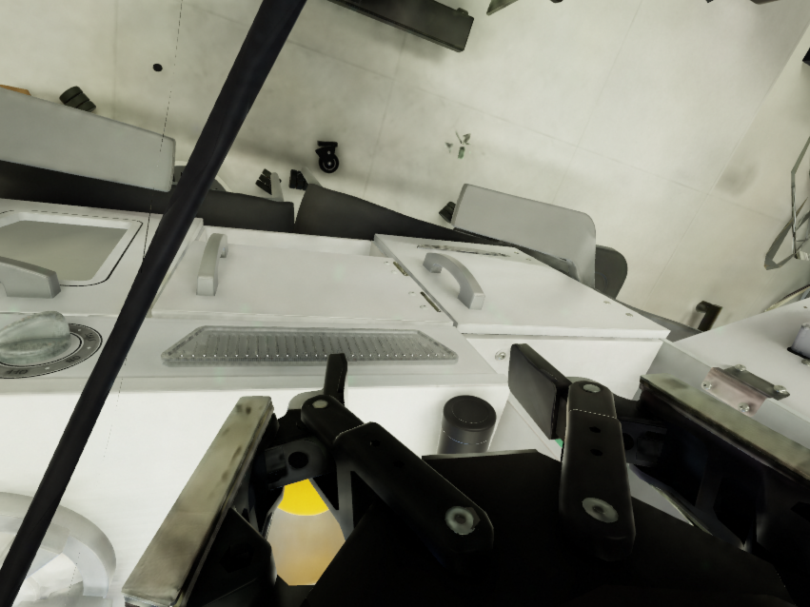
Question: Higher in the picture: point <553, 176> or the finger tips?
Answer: point <553, 176>

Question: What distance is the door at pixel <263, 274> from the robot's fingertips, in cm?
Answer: 24 cm

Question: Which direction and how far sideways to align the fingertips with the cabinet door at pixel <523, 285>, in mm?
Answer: right by 177 mm

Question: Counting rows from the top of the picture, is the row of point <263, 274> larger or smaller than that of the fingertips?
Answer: smaller

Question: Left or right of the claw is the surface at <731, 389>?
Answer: right

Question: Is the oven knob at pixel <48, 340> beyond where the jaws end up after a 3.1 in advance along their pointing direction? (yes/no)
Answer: no

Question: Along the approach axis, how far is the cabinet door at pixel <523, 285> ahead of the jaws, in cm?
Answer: 29 cm

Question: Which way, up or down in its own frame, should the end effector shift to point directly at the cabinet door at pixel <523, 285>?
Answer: down

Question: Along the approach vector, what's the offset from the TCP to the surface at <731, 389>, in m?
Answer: 0.14 m

